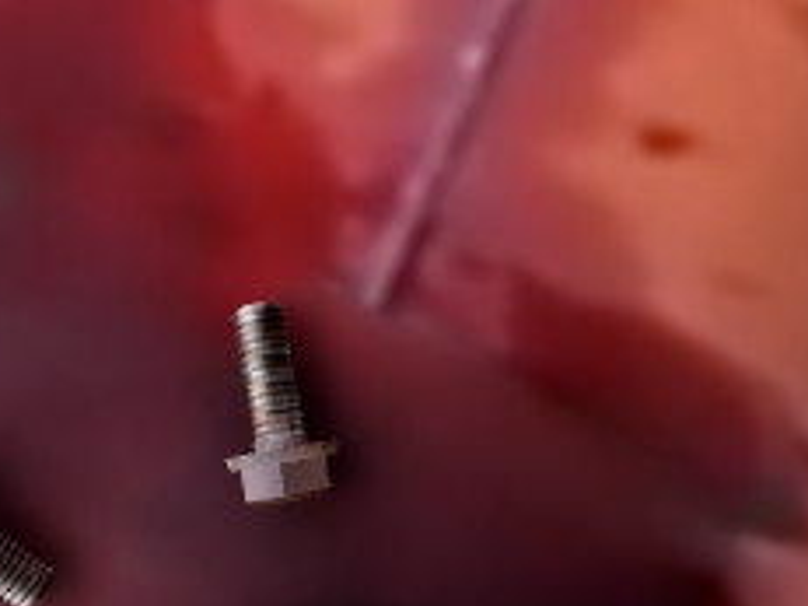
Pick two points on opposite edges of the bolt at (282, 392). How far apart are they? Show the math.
Actual span ≈ 1.9 cm
Opposite edges: (280, 500), (284, 326)
Span in the image = √((284 − 280)² + (500 − 326)²) = 174 px
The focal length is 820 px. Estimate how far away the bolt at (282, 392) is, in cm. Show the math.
Depth = focal length × actual span / span in the image = 820 × 1.9 / 174 = 9.0 cm
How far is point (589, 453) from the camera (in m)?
0.10
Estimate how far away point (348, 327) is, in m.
0.10
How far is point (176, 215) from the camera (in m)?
0.09
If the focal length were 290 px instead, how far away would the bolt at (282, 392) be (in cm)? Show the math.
Depth = focal length × actual span / span in the image = 290 × 1.9 / 174 = 3.2 cm
